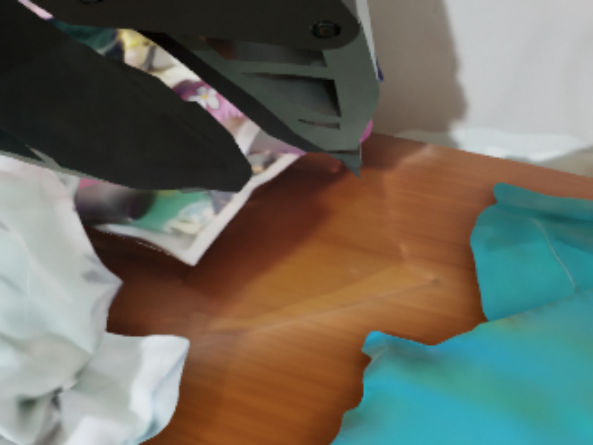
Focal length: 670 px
sensor-to-point at (537, 416) distance (meters): 0.194
distance between the point at (568, 205) and the point at (443, 400) (meters): 0.167
distance between the point at (320, 91) and the point at (114, 199) (meters): 0.210
